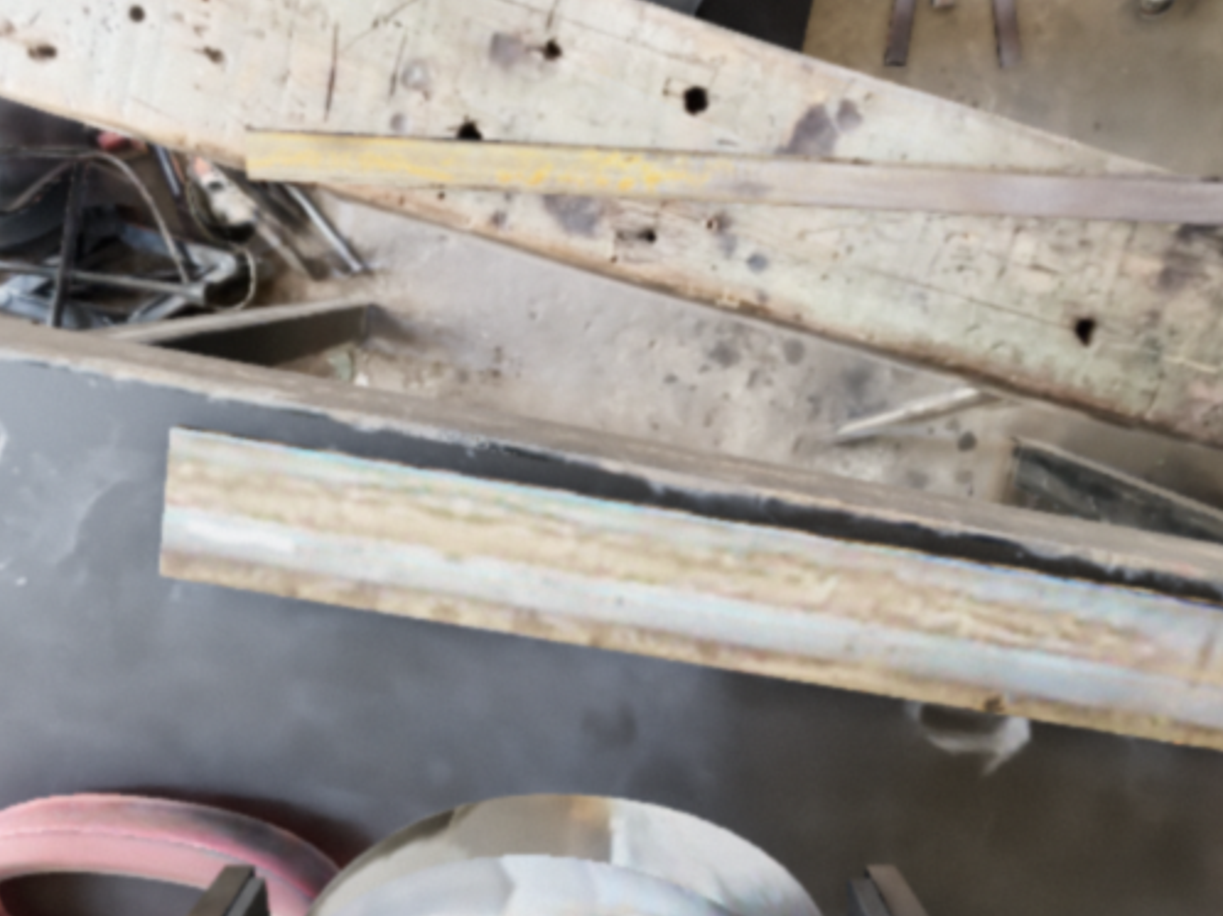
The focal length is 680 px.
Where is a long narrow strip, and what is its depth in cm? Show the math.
Location: (809, 612)
Edges: (759, 675), (783, 528)
Size in pixels = √((783 - 759)² + (675 - 528)²) = 149 px
Real size ≈ 3.1 cm
Distance from the camera = focal length · real size / size in pixels = 680 · 3.1 / 149 = 14.1 cm
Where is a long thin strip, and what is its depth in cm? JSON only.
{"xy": [543, 173], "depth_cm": 42.5}
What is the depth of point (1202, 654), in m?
0.137
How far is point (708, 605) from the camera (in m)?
0.136
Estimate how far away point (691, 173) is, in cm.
42.7
